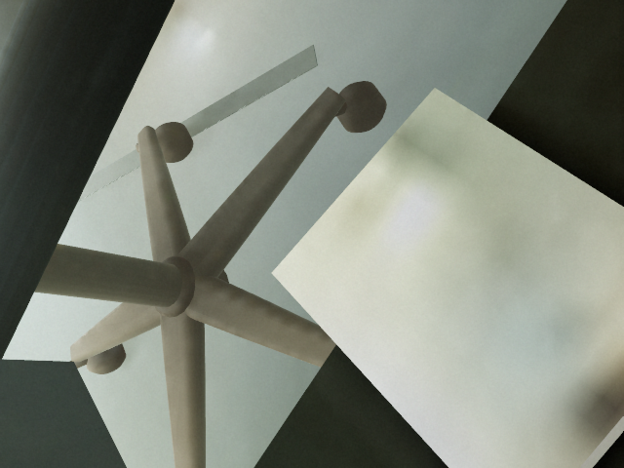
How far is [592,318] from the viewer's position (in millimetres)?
134

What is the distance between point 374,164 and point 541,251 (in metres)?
0.047

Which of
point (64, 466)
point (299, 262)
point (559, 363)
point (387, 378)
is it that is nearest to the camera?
point (559, 363)

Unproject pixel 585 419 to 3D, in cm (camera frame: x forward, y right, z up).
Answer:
(13.2, 5.2, -3.5)

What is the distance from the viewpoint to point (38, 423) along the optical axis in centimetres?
21.5

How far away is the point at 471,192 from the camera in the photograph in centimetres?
15.4

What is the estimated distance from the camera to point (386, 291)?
0.163 meters

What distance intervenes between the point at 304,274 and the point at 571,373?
70 millimetres

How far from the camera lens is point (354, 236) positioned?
17.1 centimetres

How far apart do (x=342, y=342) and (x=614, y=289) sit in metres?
0.063

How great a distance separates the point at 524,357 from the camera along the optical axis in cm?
14.1

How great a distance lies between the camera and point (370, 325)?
164mm

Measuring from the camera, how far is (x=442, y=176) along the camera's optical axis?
159 millimetres

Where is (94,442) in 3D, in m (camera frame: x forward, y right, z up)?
(0.223, -0.070, -0.067)

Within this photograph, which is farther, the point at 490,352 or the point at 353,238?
the point at 353,238

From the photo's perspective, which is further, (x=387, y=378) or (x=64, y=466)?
(x=64, y=466)

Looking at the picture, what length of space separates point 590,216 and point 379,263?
49mm

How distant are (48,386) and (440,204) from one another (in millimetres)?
149

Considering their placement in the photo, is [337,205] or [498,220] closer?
[498,220]

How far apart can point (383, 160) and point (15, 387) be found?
0.459 feet

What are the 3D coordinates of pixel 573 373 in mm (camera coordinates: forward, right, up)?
(135, 51, -27)

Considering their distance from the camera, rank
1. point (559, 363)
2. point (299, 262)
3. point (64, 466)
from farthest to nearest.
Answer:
point (64, 466) > point (299, 262) > point (559, 363)

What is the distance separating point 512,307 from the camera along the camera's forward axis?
144 mm
